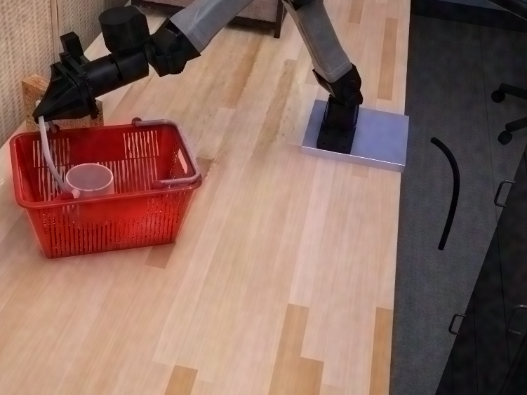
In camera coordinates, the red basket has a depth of 1.148 m.
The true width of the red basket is 0.282 m.
